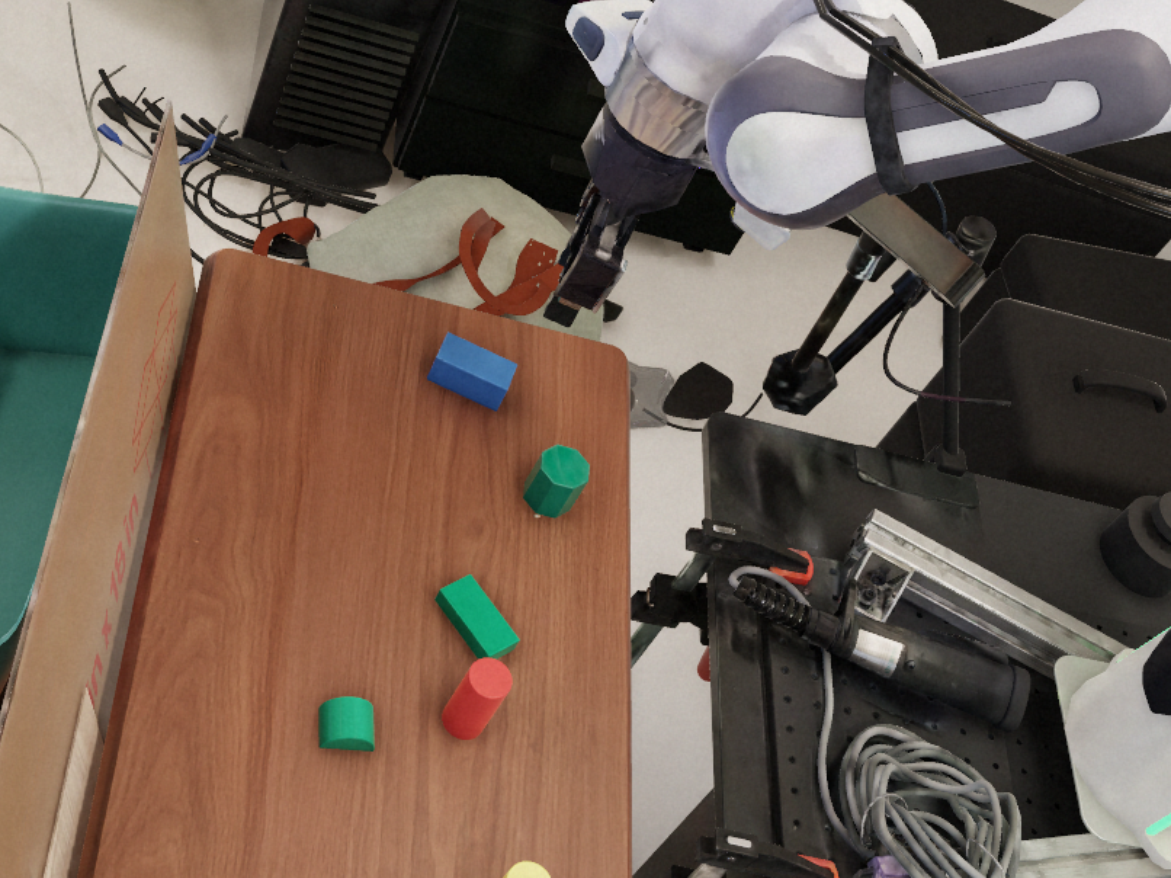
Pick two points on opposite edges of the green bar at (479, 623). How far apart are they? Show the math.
True size ~ 6.2 cm
Edge pixels: (450, 584), (503, 655)
Size in pixels = sqrt((503 - 450)**2 + (655 - 584)**2) = 89 px
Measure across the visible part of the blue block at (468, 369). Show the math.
True size ~ 5.9 cm
Edge pixels: (437, 355), (508, 388)
Size in pixels = sqrt((508 - 437)**2 + (388 - 355)**2) = 78 px
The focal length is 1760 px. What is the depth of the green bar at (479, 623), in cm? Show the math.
Depth = focal length * true size / size in pixels = 1760 * 6.2 / 89 = 122.6 cm
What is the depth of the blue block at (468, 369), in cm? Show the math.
Depth = focal length * true size / size in pixels = 1760 * 5.9 / 78 = 133.1 cm
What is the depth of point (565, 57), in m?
2.303
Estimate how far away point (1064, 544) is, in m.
1.567
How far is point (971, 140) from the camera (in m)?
0.940
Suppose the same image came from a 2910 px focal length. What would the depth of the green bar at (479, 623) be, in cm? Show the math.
Depth = focal length * true size / size in pixels = 2910 * 6.2 / 89 = 202.7 cm
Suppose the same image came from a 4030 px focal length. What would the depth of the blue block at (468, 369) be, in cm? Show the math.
Depth = focal length * true size / size in pixels = 4030 * 5.9 / 78 = 304.8 cm
